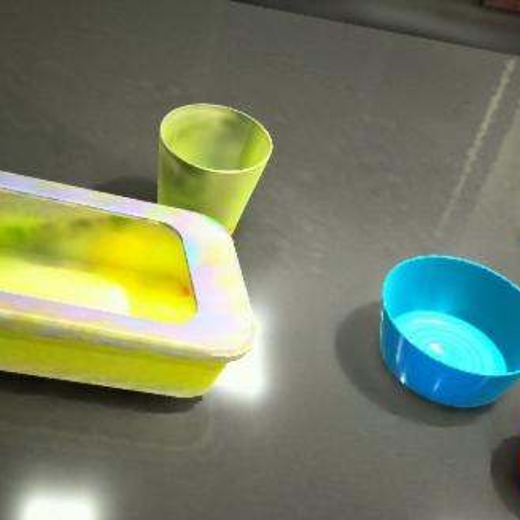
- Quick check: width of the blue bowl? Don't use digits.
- twelve centimetres
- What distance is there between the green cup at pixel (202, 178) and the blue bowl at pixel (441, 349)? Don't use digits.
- twenty-one centimetres
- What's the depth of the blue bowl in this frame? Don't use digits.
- eighty-two centimetres
